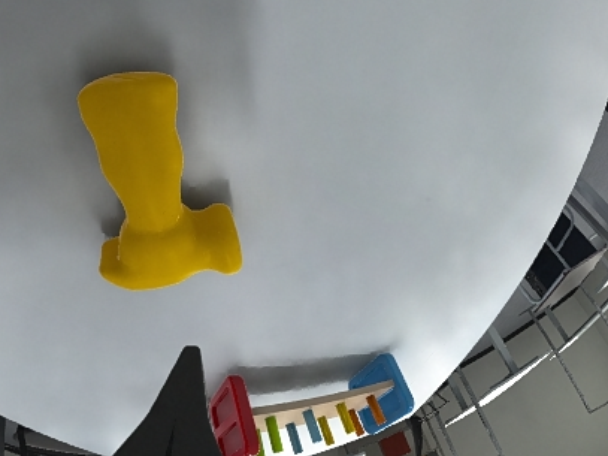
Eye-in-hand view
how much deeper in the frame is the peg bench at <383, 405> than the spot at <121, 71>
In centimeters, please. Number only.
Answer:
33.9
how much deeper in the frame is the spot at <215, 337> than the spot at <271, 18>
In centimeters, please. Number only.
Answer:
16.7
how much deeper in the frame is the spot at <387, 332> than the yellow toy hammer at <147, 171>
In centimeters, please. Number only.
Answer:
29.8
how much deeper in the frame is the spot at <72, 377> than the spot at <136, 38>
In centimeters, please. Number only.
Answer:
16.9
